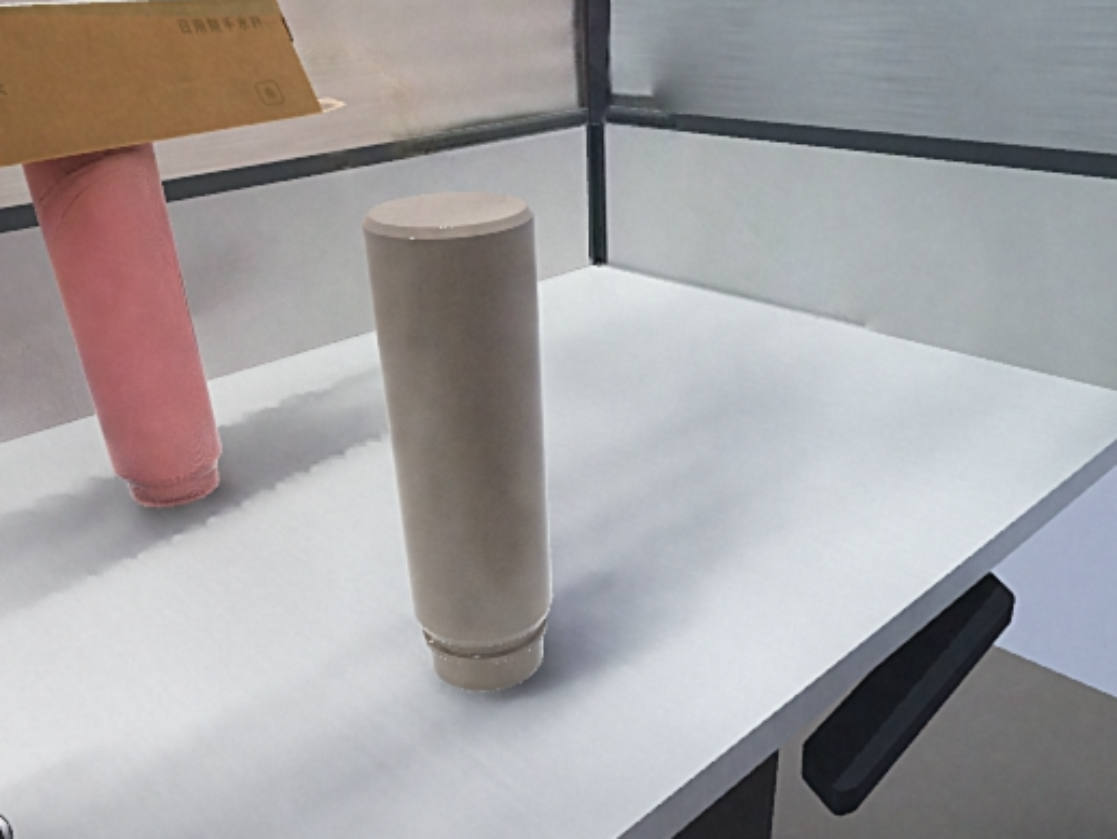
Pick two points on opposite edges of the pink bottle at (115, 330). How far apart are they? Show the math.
Actual size ≈ 5.8 cm
Edge pixels: (74, 340), (191, 313)
Apparent size = √((191 − 74)² + (340 − 313)²) = 120 px
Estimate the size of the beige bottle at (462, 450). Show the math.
Actual size ≈ 18.9 cm
Edge pixels: (446, 192), (477, 690)
Apparent size = √((477 − 446)² + (690 − 192)²) = 499 px
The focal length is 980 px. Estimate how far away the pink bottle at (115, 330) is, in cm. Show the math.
Distance from the camera = focal length × actual size / apparent size = 980 × 5.8 / 120 = 47.4 cm
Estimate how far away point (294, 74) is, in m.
0.516
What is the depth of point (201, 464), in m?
0.539
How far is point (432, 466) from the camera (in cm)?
34.1
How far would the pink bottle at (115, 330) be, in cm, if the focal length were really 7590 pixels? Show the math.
Distance from the camera = focal length × actual size / apparent size = 7590 × 5.8 / 120 = 366.9 cm
